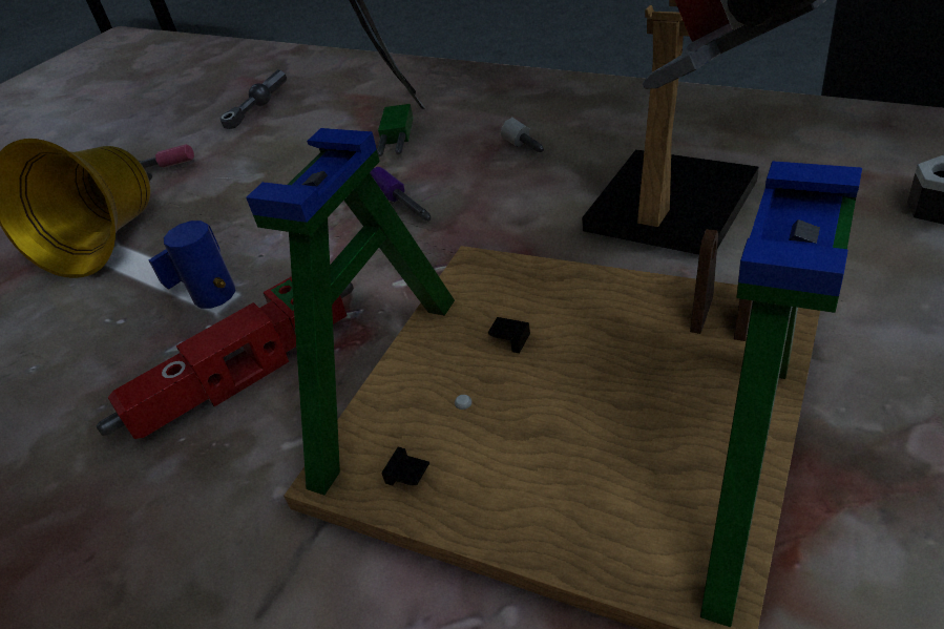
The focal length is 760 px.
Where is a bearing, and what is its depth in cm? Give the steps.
Location: (184, 247)
Endpoints: (172, 227), (209, 308)
Apparent span = sqrt((209 - 172)**2 + (308 - 227)**2) = 89 px
True span ~ 5.1 cm
Depth = focal length * true span / apparent span = 760 * 5.1 / 89 = 43.6 cm
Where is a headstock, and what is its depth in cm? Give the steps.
Location: (192, 362)
Endpoints: (186, 340), (224, 400)
Apparent span = sqrt((224 - 186)**2 + (400 - 340)**2) = 71 px
True span ~ 3.6 cm
Depth = focal length * true span / apparent span = 760 * 3.6 / 71 = 38.5 cm
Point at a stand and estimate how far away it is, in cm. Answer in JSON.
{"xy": [665, 184], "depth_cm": 41.4}
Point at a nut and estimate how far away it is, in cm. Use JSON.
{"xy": [935, 186], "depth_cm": 39.1}
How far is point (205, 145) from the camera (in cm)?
63.3
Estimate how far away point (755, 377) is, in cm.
22.3
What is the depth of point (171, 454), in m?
0.376
